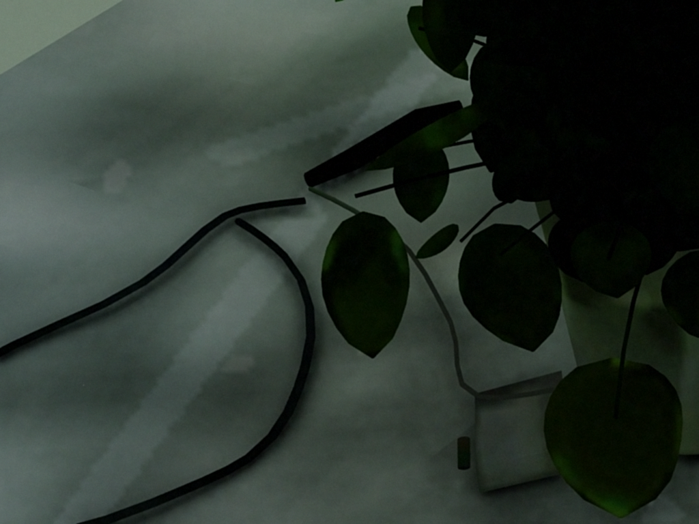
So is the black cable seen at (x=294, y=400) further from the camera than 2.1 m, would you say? no
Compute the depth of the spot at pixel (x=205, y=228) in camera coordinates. 1.56 m
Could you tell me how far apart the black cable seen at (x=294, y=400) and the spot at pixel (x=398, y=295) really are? 0.17 m
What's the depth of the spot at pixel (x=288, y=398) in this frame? 1.41 m
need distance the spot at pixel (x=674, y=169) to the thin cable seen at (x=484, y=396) 0.26 m
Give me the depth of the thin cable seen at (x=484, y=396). 1.35 m
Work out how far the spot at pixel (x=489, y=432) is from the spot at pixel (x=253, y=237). 0.29 m
